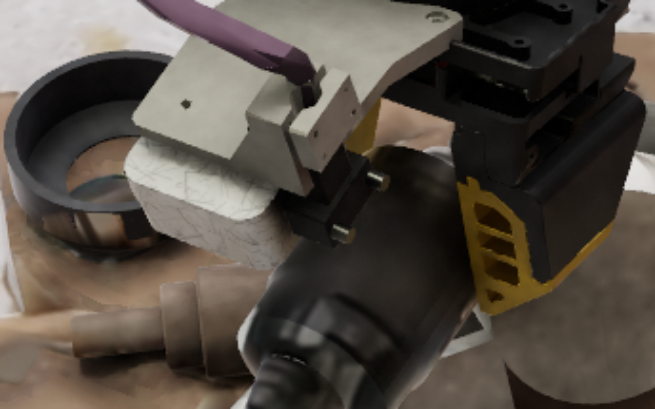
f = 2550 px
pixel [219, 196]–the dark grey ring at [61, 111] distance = 27.9cm
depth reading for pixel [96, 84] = 88.6cm
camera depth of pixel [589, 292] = 75.0cm
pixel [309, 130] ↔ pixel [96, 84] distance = 31.5cm
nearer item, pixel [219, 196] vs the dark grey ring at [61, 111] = Pixel [219, 196]
